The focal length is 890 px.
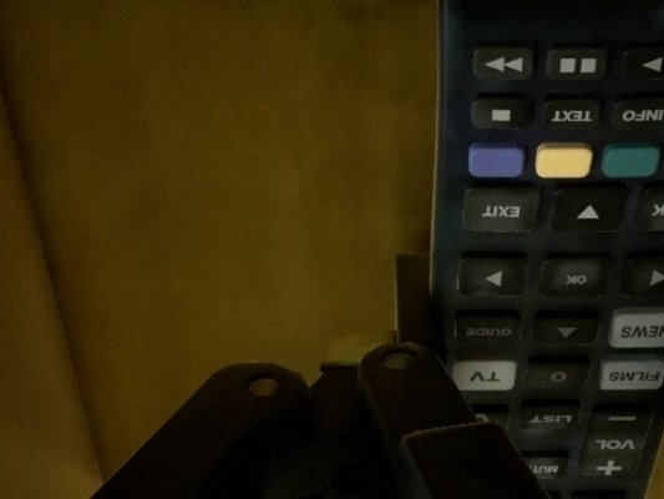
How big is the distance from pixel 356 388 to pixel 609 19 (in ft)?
0.20

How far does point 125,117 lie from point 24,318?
0.04 m

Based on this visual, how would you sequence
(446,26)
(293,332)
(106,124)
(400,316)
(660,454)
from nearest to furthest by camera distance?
1. (446,26)
2. (400,316)
3. (106,124)
4. (293,332)
5. (660,454)

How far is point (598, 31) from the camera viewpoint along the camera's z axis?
0.352ft

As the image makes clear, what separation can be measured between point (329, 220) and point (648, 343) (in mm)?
65

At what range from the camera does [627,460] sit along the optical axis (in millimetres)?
159

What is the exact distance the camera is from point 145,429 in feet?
0.67

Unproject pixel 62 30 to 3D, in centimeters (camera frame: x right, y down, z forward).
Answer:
(-4.6, -3.7, 15.4)

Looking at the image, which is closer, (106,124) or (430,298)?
(430,298)

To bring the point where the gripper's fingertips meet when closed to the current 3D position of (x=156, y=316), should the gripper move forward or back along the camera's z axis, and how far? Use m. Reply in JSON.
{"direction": "forward", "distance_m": 0.019}

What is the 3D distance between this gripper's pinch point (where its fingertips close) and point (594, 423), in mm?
27

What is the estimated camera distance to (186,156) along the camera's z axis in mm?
167

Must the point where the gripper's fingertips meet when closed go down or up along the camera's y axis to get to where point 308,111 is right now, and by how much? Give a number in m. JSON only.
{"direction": "up", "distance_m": 0.034}

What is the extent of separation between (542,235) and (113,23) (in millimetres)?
81

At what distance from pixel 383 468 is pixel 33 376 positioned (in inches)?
3.14

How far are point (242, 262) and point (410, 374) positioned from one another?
0.227 feet

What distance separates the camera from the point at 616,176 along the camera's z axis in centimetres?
11.9

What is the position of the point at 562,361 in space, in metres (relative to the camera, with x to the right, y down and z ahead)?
(0.037, 0.018, 0.143)

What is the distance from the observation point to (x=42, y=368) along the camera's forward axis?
17.5 cm

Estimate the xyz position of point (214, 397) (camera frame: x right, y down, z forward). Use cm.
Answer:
(-1.5, 1.9, 11.5)

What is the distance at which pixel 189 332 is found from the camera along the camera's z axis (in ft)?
0.62

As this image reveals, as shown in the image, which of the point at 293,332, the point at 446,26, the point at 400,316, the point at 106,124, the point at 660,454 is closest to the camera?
the point at 446,26

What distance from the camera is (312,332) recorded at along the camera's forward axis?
7.47 inches

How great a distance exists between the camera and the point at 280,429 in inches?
4.41

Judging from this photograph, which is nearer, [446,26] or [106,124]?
[446,26]

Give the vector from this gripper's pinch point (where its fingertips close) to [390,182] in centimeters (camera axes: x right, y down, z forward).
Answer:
(-2.7, -2.2, 0.2)

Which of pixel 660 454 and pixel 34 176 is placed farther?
pixel 660 454
